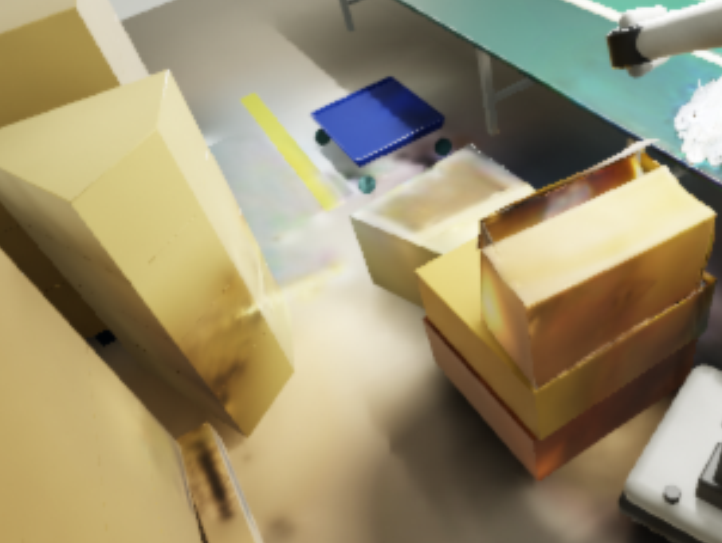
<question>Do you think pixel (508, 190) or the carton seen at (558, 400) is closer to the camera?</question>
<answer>the carton seen at (558, 400)</answer>
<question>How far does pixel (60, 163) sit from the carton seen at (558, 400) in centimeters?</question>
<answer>138 cm</answer>
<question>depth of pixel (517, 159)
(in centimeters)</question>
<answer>294 cm</answer>
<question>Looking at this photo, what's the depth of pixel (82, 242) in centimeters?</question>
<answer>173 cm</answer>
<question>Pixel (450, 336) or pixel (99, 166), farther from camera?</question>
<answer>pixel (450, 336)</answer>
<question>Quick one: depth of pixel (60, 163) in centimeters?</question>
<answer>167 cm</answer>
